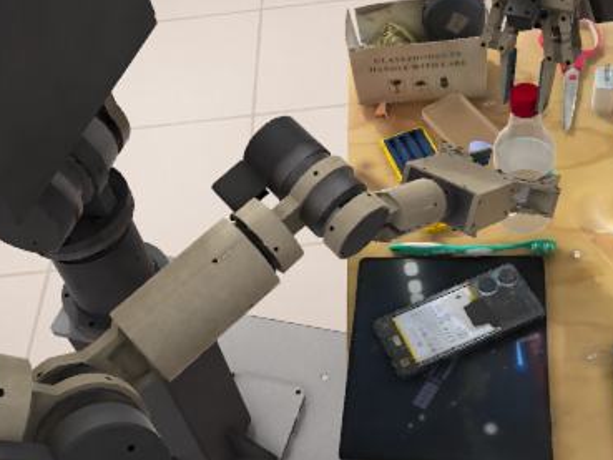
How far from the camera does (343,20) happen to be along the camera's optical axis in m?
2.623

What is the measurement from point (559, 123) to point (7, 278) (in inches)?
57.25

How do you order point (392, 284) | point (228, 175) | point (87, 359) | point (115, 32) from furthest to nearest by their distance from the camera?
1. point (392, 284)
2. point (115, 32)
3. point (228, 175)
4. point (87, 359)

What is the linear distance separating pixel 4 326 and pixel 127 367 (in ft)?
4.897

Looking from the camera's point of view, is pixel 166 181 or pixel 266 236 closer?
pixel 266 236

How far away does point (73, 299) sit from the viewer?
3.807 ft

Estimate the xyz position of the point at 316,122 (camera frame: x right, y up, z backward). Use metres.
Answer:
(0.025, 0.274, -2.373)

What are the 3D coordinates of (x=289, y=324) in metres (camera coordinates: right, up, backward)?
(-0.028, -0.161, -1.613)

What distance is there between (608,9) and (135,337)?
5.643 ft

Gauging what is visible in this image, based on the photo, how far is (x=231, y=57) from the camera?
2.598m

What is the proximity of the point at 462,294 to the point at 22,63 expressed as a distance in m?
0.516

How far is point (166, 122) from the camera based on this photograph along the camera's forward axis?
2468 millimetres

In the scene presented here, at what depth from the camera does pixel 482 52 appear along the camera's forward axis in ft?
3.918

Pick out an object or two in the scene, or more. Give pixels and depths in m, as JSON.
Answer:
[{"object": "cardboard box", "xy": [371, 72], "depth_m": 1.234}, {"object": "black printed mouse mat", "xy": [459, 412], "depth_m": 0.950}, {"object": "opened phone", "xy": [432, 331], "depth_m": 1.010}]

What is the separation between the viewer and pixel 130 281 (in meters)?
1.109

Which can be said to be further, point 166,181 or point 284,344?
point 166,181

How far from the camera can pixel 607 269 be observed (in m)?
1.033

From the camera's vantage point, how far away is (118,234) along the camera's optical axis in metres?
1.043
